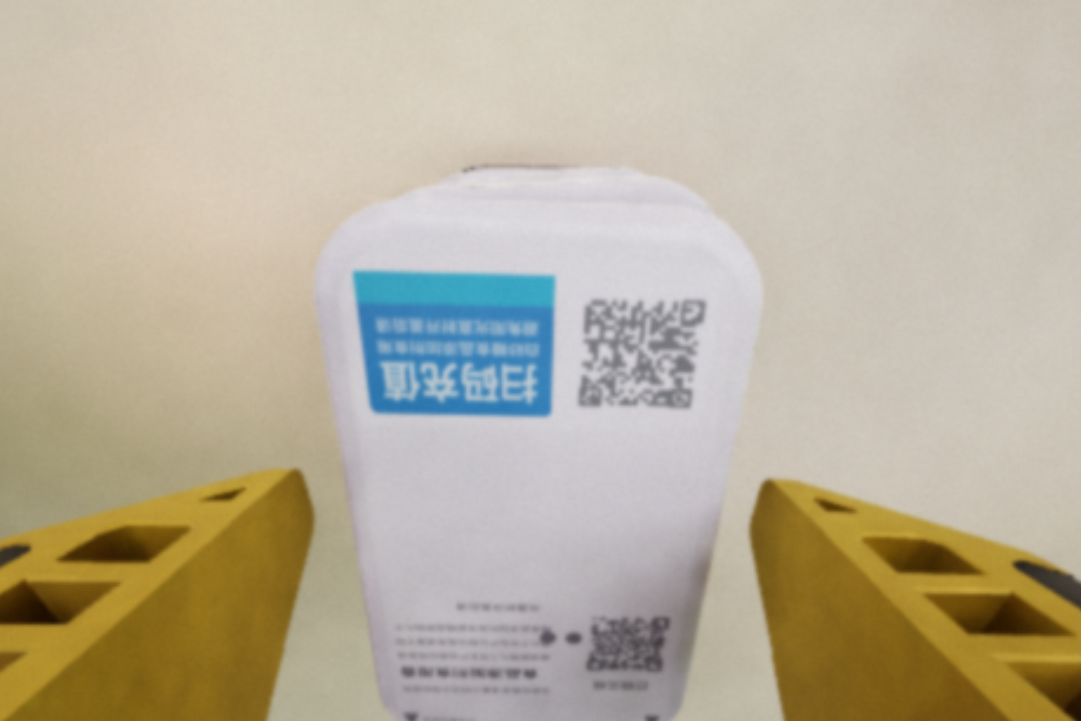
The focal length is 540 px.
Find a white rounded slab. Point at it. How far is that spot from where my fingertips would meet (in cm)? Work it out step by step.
Where the fingertips would meet: at (534, 491), depth ≈ 9.6 cm
White rounded slab: at (451, 366), depth ≈ 7.2 cm
Forward = object depth − fingertip depth = 7.2 − 9.6 = -2.4 cm
Right of the fingertips ≈ -1.0 cm
Down from the fingertips ≈ -2.2 cm
Total distance = √(forward² + right² + down²) = √((-2.4)² + (-1.0)² + (-2.2)²) = 3.4 cm
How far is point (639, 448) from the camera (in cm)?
7.8
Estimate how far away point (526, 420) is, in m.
0.08
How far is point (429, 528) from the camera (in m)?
0.08
